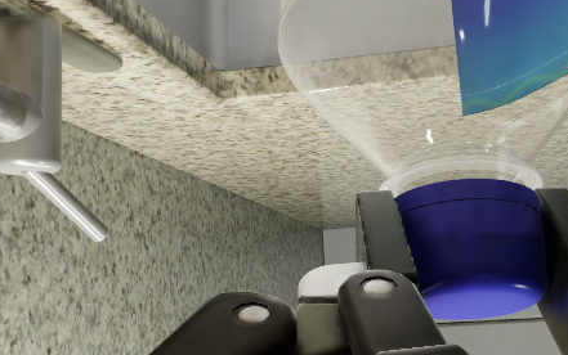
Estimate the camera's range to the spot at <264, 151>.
112.7 centimeters
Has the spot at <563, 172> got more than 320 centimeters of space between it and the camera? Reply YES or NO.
NO
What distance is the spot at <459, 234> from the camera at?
14.8 centimeters
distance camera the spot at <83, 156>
95.0 centimeters
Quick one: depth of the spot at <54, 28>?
59.0 centimeters
